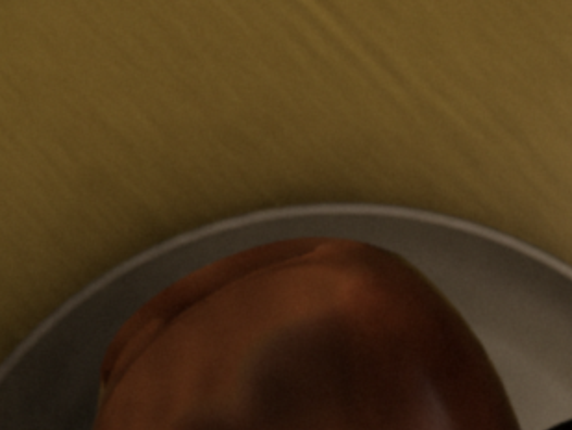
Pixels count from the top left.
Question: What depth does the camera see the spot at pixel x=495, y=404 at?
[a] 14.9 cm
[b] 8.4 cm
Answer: b

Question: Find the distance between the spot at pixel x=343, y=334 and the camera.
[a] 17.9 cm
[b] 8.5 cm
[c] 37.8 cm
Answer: b

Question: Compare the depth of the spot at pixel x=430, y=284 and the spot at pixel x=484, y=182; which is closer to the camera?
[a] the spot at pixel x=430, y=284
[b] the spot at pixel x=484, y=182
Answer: a

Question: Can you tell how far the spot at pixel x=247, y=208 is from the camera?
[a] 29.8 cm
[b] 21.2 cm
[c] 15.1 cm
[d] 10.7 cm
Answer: a

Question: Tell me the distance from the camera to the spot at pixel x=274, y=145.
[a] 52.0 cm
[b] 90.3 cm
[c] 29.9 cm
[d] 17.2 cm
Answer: c

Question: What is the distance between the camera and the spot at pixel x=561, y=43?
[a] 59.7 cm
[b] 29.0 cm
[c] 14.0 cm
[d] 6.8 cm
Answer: b

